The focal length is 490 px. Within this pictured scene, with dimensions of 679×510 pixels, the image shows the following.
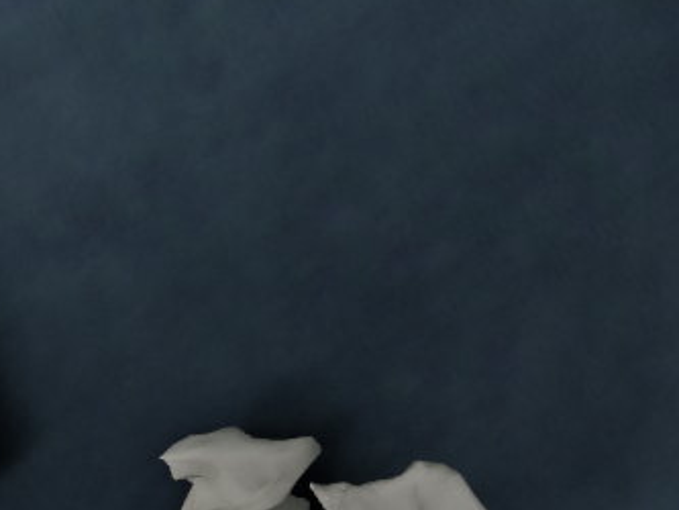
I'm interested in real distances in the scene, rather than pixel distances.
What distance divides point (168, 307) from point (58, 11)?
0.366ft

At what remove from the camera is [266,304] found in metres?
0.176

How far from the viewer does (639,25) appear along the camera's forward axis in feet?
0.491

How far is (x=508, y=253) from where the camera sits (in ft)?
0.502

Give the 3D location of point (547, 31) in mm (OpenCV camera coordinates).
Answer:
(73, -77, 159)

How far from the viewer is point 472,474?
0.147 meters

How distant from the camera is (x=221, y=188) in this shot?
187mm

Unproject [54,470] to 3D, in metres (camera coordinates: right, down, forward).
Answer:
(-0.084, 0.071, 0.190)

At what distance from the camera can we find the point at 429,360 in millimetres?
156

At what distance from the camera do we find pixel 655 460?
12.9 cm

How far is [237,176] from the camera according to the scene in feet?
0.609

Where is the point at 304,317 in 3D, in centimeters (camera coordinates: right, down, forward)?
(-0.7, 2.1, 17.1)

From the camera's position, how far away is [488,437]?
5.78 inches
